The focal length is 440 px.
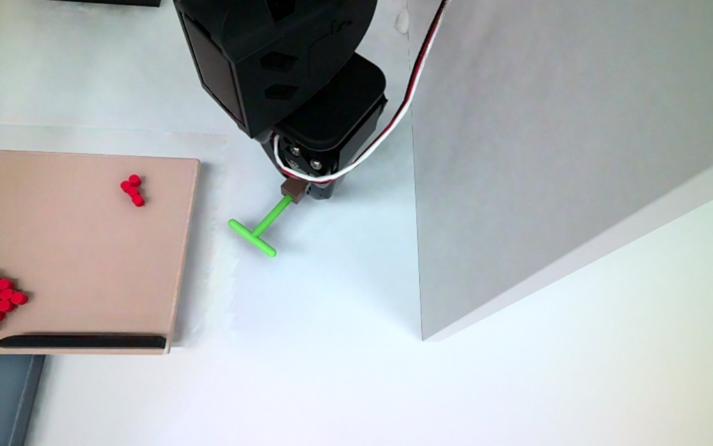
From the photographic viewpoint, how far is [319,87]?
0.159 metres

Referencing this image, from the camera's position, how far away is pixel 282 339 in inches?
9.71

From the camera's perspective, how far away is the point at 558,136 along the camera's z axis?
11.7 centimetres

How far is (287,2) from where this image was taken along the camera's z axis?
13.4 centimetres

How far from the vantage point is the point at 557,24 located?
0.120 metres

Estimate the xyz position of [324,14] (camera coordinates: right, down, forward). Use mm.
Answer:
(-10, -63, 132)

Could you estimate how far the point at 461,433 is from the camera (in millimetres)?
236

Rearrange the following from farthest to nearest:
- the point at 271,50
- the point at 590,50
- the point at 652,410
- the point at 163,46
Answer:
the point at 163,46 → the point at 652,410 → the point at 271,50 → the point at 590,50

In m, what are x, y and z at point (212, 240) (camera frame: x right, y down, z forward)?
(-0.087, 0.011, 0.266)

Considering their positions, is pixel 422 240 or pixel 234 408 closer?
pixel 234 408

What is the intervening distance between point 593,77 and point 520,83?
0.131ft

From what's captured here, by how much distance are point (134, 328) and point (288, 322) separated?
8.0cm

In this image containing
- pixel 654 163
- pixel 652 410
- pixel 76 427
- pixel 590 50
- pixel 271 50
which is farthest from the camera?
pixel 652 410

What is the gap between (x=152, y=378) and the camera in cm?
23.3

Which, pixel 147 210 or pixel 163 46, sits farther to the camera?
pixel 163 46

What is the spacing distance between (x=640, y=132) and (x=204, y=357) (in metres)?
0.226

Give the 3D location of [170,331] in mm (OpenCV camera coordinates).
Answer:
(-96, 56, 227)

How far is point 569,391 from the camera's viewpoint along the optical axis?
24.9cm

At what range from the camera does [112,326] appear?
0.736ft

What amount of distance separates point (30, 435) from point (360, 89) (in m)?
0.232

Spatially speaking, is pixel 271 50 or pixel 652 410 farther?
pixel 652 410

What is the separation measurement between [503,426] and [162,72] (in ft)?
1.037

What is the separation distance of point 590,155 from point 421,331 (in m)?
0.173
